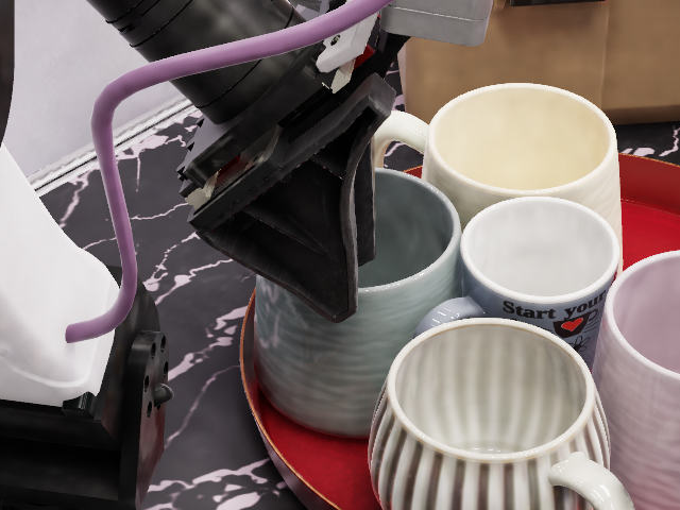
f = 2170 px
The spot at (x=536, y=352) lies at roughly 94.3cm from the camera.
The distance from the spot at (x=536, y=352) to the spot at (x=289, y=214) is 13.1cm.
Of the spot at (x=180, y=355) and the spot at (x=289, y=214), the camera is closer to the spot at (x=289, y=214).
